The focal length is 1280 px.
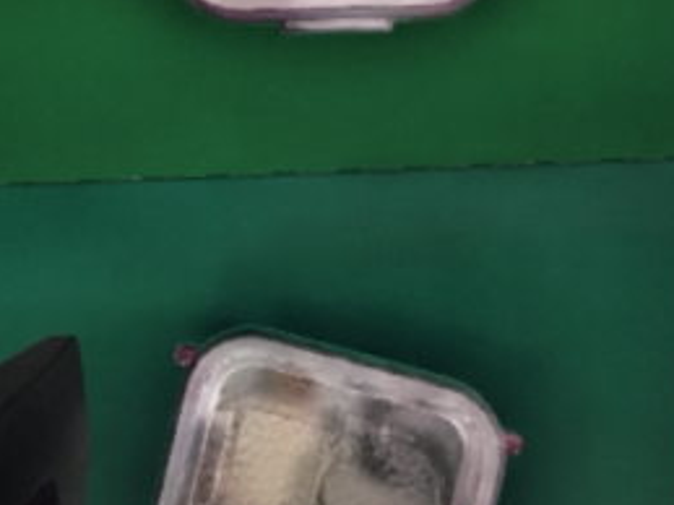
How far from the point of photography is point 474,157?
188 mm

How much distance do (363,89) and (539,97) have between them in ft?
0.085

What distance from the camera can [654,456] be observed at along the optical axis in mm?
186

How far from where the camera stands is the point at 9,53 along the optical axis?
187 mm

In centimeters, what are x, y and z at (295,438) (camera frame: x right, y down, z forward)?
(-0.6, 2.6, 17.9)

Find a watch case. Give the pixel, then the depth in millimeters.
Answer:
(295,490), 179 millimeters

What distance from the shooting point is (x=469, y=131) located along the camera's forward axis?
0.188 metres

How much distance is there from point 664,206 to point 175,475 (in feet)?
0.263

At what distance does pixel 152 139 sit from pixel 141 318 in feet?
0.086

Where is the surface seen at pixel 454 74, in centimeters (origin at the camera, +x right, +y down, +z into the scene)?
(1.7, -2.6, 18.8)

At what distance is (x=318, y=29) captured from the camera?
7.05 inches

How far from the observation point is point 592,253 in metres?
0.186

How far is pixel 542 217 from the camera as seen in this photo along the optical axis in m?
0.187

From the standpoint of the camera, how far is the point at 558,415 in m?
0.186

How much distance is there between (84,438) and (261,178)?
0.228 feet
